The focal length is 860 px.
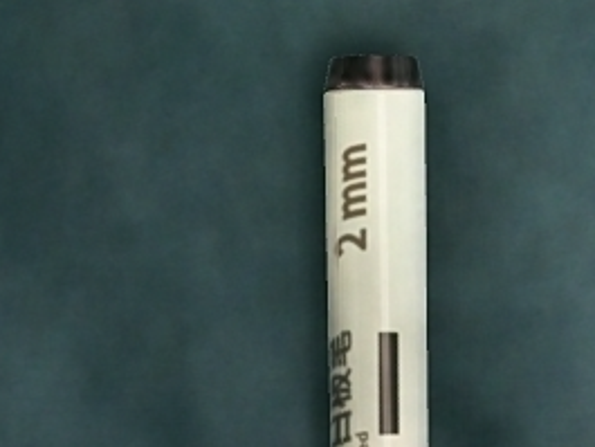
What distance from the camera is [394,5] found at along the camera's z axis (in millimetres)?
140

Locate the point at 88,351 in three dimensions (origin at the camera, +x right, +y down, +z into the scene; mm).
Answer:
(-36, 22, 152)

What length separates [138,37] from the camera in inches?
5.68

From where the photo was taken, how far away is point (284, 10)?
142 mm

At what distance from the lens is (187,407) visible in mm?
152

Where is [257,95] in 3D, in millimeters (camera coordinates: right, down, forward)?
(-7, -22, 144)

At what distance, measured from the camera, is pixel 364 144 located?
12.6 cm

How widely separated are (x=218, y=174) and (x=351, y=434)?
0.05 meters

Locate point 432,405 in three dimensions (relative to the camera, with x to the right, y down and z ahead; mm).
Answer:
(23, 31, 148)

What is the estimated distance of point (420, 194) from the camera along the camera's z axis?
13.0cm

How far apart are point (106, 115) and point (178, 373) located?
4.6 cm

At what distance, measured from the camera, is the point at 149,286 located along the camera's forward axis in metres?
0.15

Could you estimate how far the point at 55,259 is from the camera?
0.15m

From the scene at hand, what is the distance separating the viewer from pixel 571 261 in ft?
0.47
